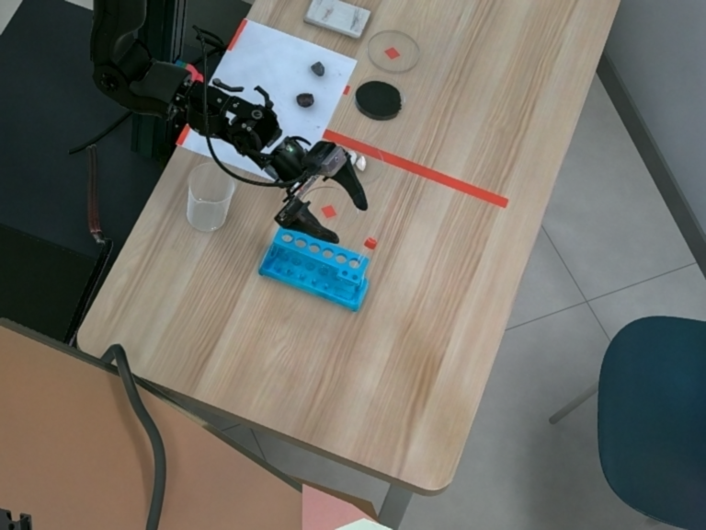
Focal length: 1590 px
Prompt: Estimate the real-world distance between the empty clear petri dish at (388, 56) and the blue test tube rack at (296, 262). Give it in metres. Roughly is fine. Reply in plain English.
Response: As the crow flies, the empty clear petri dish at (388, 56) to the blue test tube rack at (296, 262) is 0.5 meters.

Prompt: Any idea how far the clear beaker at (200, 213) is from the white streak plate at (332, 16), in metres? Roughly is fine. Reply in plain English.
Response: Measured point to point, the clear beaker at (200, 213) and the white streak plate at (332, 16) are 0.5 meters apart.

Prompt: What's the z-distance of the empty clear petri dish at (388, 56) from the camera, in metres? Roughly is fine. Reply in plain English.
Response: Relative to the camera, the empty clear petri dish at (388, 56) sits at a depth of 2.8 meters.

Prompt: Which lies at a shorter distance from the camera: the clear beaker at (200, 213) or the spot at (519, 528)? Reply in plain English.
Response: Of the clear beaker at (200, 213) and the spot at (519, 528), the shallower in depth is the clear beaker at (200, 213).

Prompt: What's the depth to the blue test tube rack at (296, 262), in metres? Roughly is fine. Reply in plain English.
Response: From the viewpoint of this photo, the blue test tube rack at (296, 262) is 2.5 meters away.

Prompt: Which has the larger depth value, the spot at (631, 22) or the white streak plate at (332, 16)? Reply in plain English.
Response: Out of the spot at (631, 22) and the white streak plate at (332, 16), the one further from the camera is the spot at (631, 22).

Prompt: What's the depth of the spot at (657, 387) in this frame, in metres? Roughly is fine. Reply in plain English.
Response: The distance between the camera and the spot at (657, 387) comes out to 2.8 meters.

